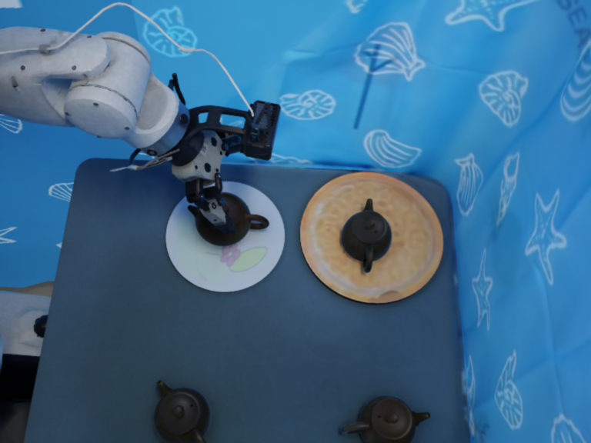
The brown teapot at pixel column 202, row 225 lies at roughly one hundred centimetres from the camera.
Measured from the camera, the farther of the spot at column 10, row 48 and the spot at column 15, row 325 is the spot at column 15, row 325.
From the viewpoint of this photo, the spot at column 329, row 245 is one hundred five centimetres away.
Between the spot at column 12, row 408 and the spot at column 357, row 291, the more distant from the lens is the spot at column 12, row 408.
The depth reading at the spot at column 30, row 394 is one hundred forty-nine centimetres.
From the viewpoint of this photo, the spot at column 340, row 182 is one hundred nine centimetres away.
